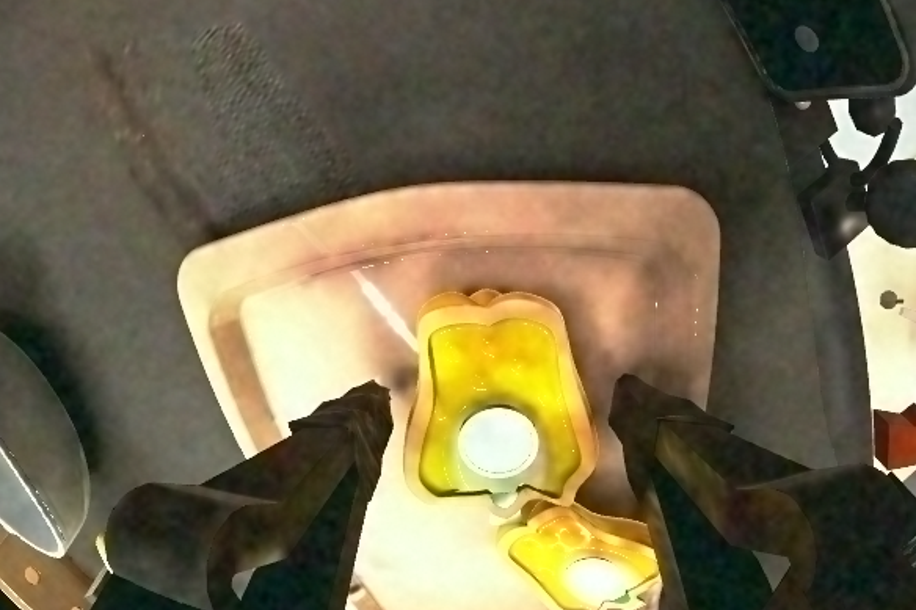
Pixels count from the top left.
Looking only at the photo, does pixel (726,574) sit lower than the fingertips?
yes
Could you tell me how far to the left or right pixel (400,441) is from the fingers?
1.2 inches left
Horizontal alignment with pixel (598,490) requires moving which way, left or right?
right
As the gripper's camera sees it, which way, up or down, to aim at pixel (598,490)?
down
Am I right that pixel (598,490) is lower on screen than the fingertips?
yes
